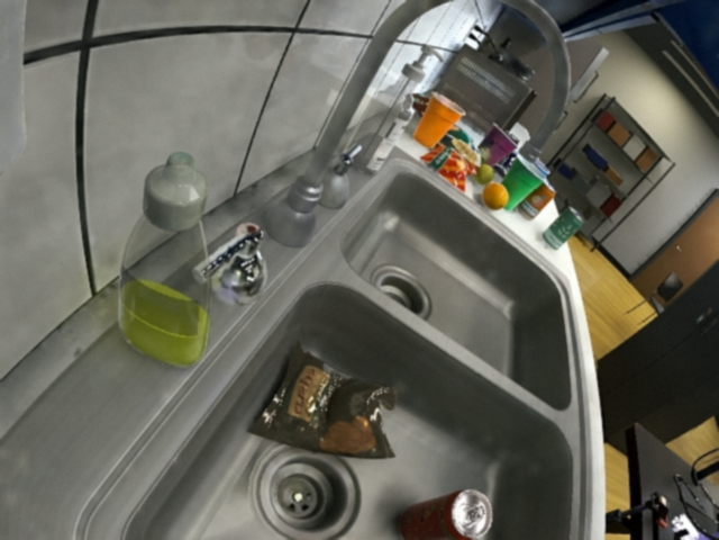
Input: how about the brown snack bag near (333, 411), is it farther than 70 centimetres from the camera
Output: Nope
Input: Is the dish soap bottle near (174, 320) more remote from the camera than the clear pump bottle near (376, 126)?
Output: Nope
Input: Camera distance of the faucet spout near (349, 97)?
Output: 28.1 centimetres
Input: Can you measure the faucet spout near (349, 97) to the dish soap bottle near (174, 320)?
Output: 22.2 centimetres
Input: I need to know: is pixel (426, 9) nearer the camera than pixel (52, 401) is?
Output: Nope
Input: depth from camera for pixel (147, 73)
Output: 16.0 centimetres
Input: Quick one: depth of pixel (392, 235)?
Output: 72.3 centimetres
